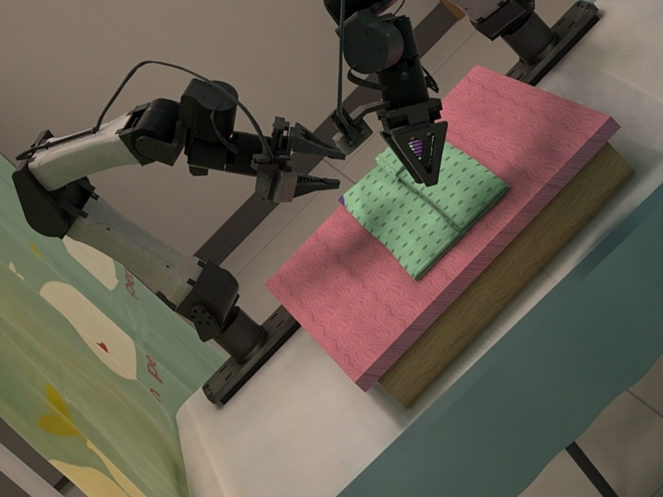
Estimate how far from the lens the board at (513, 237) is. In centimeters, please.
It's roughly 217 centimeters from the lens.
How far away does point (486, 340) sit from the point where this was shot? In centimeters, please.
Maybe 218 centimeters.
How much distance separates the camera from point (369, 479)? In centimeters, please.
It's about 218 centimeters away.
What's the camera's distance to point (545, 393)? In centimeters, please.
The camera is 219 centimeters from point (545, 393).
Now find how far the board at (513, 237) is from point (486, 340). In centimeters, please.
They're about 13 centimeters apart.
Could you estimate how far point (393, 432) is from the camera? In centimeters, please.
Point (393, 432) sits about 219 centimeters away.
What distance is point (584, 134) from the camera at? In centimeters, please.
Somewhere near 218 centimeters.
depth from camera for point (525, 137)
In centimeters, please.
It's roughly 230 centimeters from the lens.
